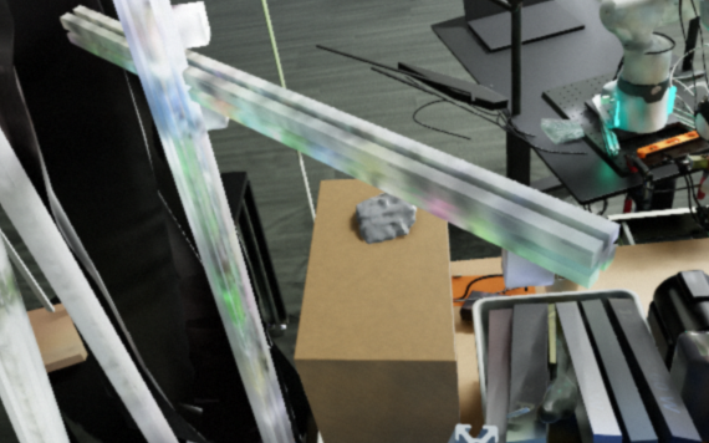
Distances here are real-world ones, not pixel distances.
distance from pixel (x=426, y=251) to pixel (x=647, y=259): 59.5 cm.
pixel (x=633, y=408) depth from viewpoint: 102.0 cm.
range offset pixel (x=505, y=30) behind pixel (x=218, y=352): 118.6 cm.
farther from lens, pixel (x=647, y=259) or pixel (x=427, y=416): Pixel (x=647, y=259).
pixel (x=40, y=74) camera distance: 83.2 cm.
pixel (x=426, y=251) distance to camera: 113.7 cm.
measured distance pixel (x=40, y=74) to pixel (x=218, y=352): 69.6 cm.
